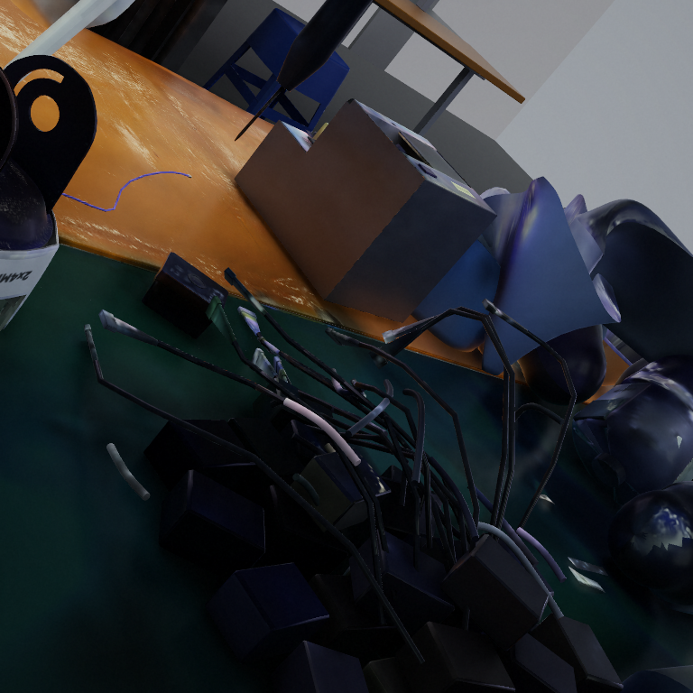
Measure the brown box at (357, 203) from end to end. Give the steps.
Actual size ~ 22.6 cm
Edges: (271, 128), (442, 278)
Apparent size = sqrt((442 - 271)**2 + (278 - 128)**2) = 227 px
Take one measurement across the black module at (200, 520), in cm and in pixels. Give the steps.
Actual size ~ 6.4 cm
Edges: (163, 500), (262, 554)
Apparent size = sqrt((262 - 163)**2 + (554 - 500)**2) = 113 px
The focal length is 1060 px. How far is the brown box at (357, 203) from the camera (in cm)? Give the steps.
Depth = focal length * actual size / apparent size = 1060 * 22.6 / 227 = 105.5 cm
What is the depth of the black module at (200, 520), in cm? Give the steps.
Depth = focal length * actual size / apparent size = 1060 * 6.4 / 113 = 60.0 cm
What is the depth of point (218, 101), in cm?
129.0
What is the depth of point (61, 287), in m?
0.70
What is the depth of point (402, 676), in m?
0.56
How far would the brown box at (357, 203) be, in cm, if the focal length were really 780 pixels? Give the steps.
Depth = focal length * actual size / apparent size = 780 * 22.6 / 227 = 77.7 cm
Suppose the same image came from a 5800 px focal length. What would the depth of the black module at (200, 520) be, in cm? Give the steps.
Depth = focal length * actual size / apparent size = 5800 * 6.4 / 113 = 328.5 cm
